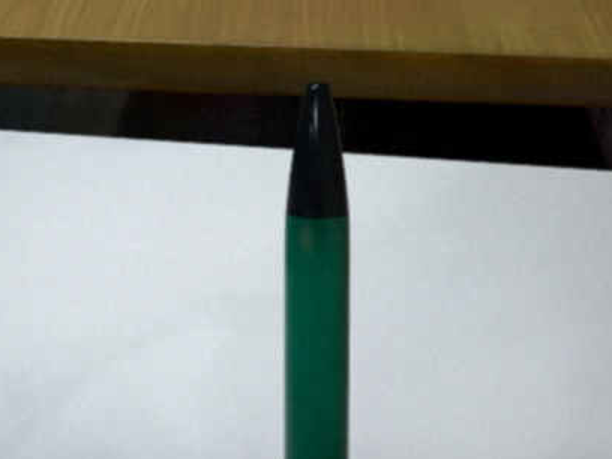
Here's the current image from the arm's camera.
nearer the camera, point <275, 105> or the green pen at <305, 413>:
green pen at <305, 413>
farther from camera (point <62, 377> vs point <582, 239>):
point <582, 239>
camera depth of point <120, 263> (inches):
12.9
